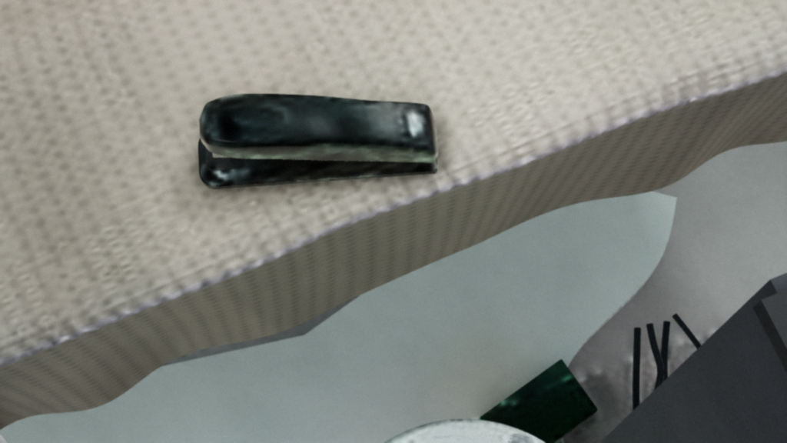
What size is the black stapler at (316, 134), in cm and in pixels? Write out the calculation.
True size ≈ 11.8 cm
Edges: (198, 143), (435, 126)
Size in pixels = √((435 − 198)² + (143 − 126)²) = 238 px
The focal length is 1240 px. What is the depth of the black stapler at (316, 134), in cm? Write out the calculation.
Distance = focal length × true size / size in pixels = 1240 × 11.8 / 238 = 61.5 cm
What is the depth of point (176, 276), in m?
0.62
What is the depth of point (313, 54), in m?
0.66
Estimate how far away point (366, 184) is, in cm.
63.6
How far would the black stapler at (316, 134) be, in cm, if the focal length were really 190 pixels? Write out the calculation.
Distance = focal length × true size / size in pixels = 190 × 11.8 / 238 = 9.4 cm
